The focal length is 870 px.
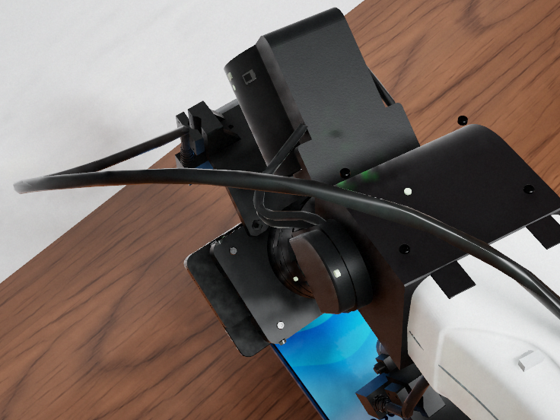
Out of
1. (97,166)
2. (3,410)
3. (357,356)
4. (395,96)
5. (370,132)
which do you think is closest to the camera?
(370,132)

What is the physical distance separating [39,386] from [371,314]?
1.209 ft

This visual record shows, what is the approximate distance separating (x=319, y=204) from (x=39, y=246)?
401mm

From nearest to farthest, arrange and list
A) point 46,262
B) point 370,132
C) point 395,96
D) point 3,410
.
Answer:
point 370,132 < point 3,410 < point 46,262 < point 395,96

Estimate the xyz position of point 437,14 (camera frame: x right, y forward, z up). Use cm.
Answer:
(14.5, 80.6, 18.1)

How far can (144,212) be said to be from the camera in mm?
701

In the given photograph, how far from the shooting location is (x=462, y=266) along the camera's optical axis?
0.945 feet

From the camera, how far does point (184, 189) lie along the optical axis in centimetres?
71.1

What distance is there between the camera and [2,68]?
547 millimetres

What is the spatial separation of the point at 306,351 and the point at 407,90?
0.298 meters

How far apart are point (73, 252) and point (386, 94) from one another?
0.348 meters

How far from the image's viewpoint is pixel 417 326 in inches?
11.71

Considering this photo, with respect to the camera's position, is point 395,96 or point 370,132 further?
point 395,96

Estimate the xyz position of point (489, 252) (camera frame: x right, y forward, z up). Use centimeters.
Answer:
(6.2, 25.7, -1.2)

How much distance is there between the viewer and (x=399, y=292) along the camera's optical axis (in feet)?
0.957

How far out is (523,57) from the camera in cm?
77.4

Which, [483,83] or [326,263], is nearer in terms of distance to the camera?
[326,263]

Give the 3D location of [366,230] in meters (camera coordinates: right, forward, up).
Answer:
(0.030, 0.300, -0.007)

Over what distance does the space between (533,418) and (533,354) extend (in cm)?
1.9

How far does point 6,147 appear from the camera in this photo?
0.590m

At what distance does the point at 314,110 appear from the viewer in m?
0.362

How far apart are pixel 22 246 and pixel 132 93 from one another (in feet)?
0.473

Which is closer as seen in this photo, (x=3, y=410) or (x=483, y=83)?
(x=3, y=410)
